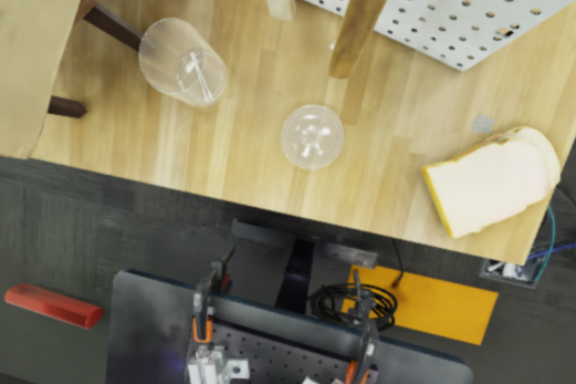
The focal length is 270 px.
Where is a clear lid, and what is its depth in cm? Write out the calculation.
Position in the image: (309, 144)
Endpoints: (312, 104), (312, 170)
Apparent span = 170 − 104 = 66 px
Real span ≈ 9.5 cm
Distance from the camera = focal length × real span ÷ apparent span = 270 × 9.5 ÷ 66 = 38.9 cm
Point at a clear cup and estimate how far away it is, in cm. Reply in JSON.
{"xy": [184, 82], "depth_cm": 41.5}
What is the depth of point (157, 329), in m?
0.479
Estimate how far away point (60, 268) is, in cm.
141.3
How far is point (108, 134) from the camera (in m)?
0.459
